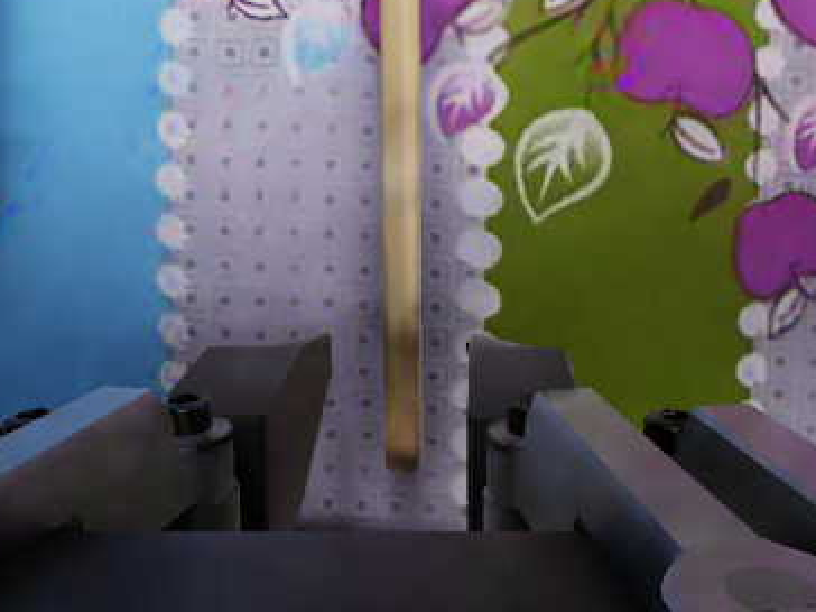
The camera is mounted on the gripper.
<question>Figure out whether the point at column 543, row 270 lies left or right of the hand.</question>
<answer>Right.</answer>
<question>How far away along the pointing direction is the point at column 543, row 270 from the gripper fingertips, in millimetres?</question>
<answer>10 millimetres.</answer>
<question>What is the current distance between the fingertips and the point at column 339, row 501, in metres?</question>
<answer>0.03 metres.</answer>
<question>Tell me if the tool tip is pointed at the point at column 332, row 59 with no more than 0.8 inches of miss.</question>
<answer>No.</answer>
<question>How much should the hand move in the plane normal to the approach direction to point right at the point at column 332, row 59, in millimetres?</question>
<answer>Left: 13 millimetres, up: 50 millimetres.</answer>
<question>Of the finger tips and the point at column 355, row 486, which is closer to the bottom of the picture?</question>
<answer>The point at column 355, row 486.</answer>
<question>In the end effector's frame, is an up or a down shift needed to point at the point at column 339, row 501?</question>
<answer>Down.</answer>
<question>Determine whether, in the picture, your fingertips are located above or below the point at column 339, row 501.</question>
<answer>Above.</answer>
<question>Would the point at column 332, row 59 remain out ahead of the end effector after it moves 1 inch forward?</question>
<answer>No.</answer>
